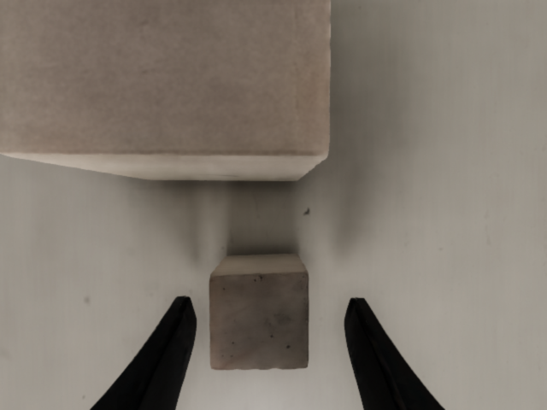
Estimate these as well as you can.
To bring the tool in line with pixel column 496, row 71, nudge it right.
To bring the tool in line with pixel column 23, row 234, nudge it left.
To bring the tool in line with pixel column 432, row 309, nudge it right.
